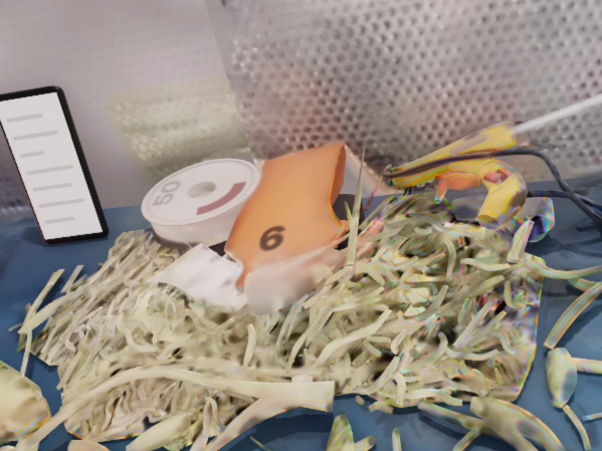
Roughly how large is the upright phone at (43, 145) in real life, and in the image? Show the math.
Physical size ≈ 15.8 cm
Edge pixels: (25, 90), (76, 241)
Size in pixels = √((76 - 25)² + (241 - 90)²) = 159 px
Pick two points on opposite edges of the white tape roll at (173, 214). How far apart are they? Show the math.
Physical size ≈ 9.1 cm
Edge pixels: (150, 222), (250, 189)
Size in pixels = √((250 - 150)² + (222 - 189)²) = 105 px
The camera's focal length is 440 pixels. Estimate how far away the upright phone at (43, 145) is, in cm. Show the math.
Depth = focal length · physical size / size in pixels = 440 · 15.8 / 159 = 43.7 cm
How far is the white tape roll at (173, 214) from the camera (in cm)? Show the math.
Depth = focal length · physical size / size in pixels = 440 · 9.1 / 105 = 38.1 cm
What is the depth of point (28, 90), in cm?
44.2
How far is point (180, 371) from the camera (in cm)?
29.1
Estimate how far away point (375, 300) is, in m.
0.33
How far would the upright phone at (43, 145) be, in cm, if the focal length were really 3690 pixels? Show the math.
Depth = focal length · physical size / size in pixels = 3690 · 15.8 / 159 = 366.7 cm
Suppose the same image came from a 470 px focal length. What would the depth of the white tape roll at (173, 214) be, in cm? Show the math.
Depth = focal length · physical size / size in pixels = 470 · 9.1 / 105 = 40.7 cm
